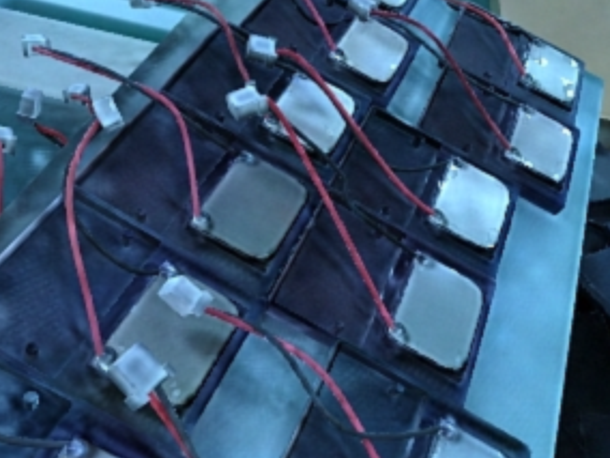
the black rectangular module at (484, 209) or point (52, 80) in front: The black rectangular module at (484, 209).
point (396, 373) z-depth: 0.092 meters.
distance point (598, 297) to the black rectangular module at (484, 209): 0.062 meters.
